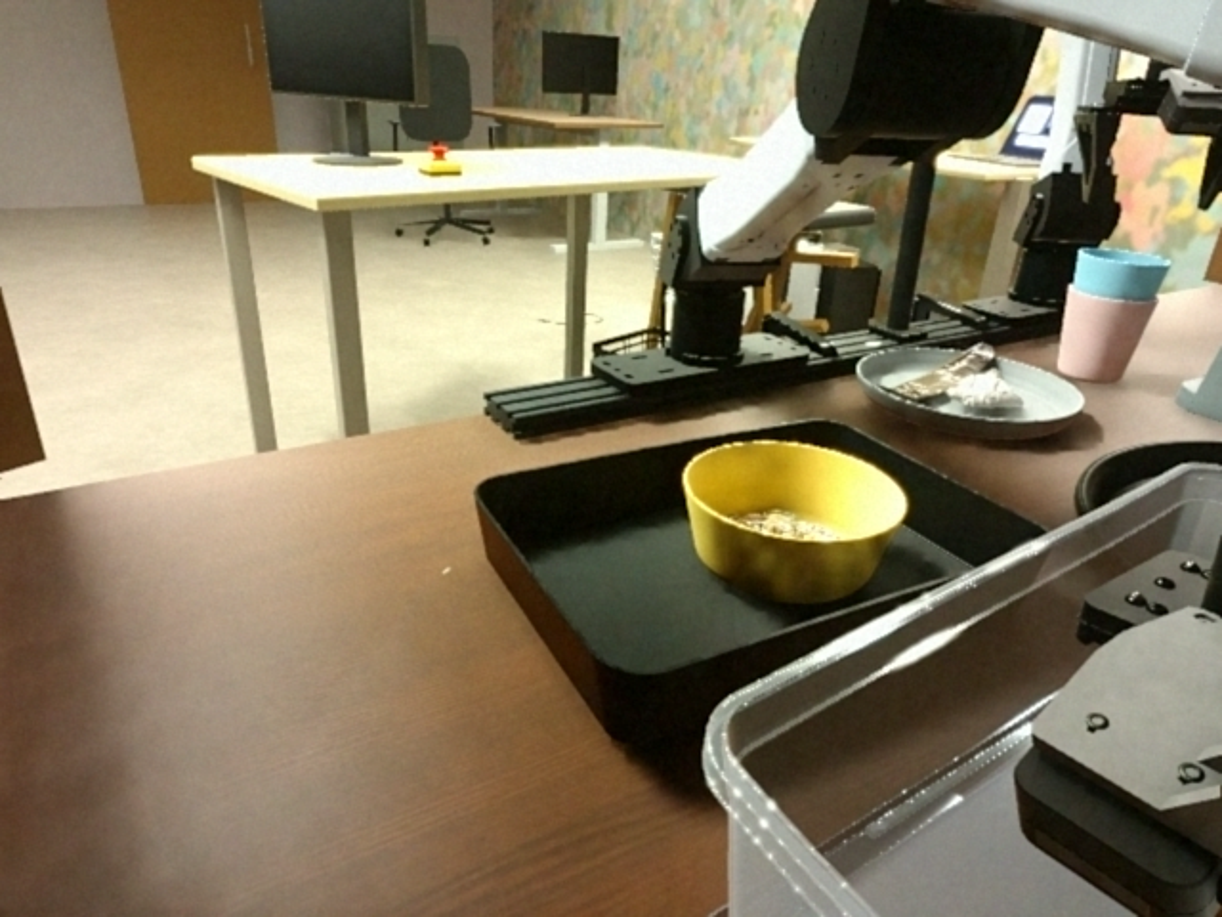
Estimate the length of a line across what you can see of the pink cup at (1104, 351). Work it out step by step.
Real span ≈ 8.3 cm
Opposite edges: (1100, 383), (1112, 299)
Span in pixels = √((1112 − 1100)² + (383 − 299)²) = 85 px
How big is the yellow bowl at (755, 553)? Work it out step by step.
Real span ≈ 10.3 cm
Opposite edges: (689, 508), (891, 537)
Span in pixels = √((891 − 689)² + (537 − 508)²) = 204 px
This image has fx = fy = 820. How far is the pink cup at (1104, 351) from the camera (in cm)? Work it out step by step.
Depth = focal length × real span ÷ span in pixels = 820 × 8.3 ÷ 85 = 80.1 cm
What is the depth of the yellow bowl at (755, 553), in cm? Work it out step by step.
Depth = focal length × real span ÷ span in pixels = 820 × 10.3 ÷ 204 = 41.4 cm
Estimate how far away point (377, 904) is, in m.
0.271
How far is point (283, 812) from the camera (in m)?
0.302
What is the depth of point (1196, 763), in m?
0.182
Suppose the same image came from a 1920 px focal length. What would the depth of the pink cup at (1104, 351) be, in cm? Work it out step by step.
Depth = focal length × real span ÷ span in pixels = 1920 × 8.3 ÷ 85 = 187.5 cm
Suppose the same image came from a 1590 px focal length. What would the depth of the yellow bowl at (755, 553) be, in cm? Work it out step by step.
Depth = focal length × real span ÷ span in pixels = 1590 × 10.3 ÷ 204 = 80.3 cm
